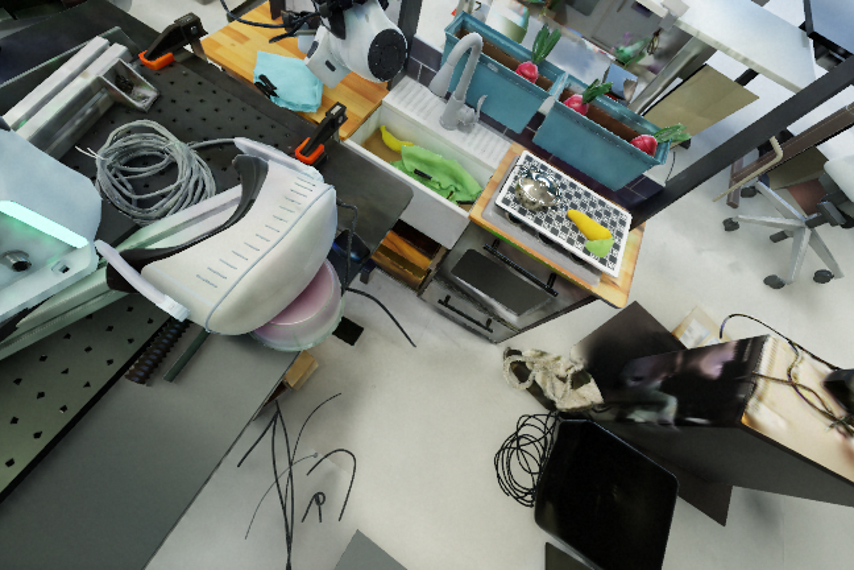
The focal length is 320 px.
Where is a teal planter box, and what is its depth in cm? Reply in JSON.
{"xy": [608, 122], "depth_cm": 71.9}
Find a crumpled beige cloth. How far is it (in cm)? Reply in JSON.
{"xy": [571, 395], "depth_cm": 117.0}
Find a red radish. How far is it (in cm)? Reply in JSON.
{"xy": [577, 104], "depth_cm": 66.8}
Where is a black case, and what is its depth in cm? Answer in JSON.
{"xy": [575, 508], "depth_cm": 91.4}
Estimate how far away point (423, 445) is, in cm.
104.3
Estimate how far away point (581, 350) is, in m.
1.29
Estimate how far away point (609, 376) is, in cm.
127.5
